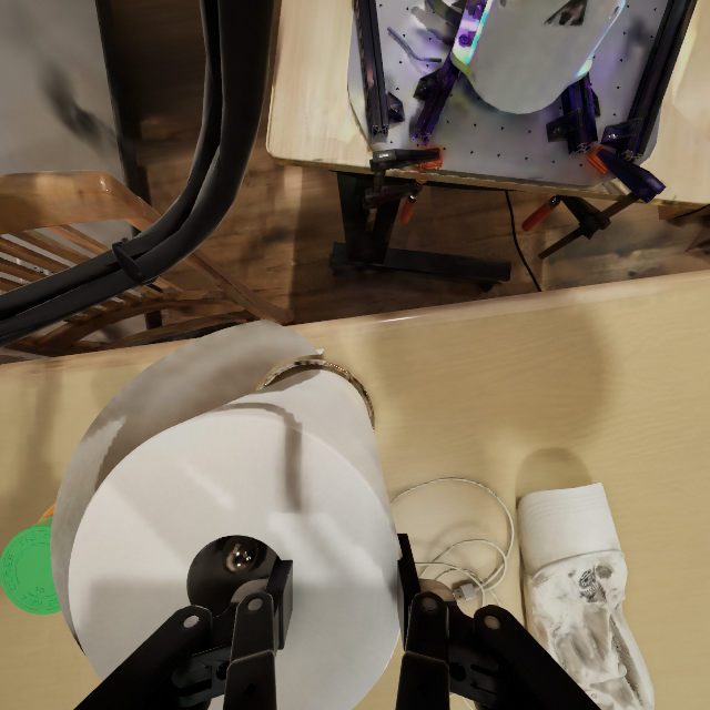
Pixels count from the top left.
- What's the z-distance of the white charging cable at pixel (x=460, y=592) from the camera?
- 15.8 in
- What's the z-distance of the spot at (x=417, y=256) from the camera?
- 42.9 in
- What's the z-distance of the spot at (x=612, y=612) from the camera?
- 14.4 in
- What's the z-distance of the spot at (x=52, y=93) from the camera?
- 34.4 in
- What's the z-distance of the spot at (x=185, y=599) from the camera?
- 4.9 in
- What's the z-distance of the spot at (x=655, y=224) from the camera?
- 46.0 in
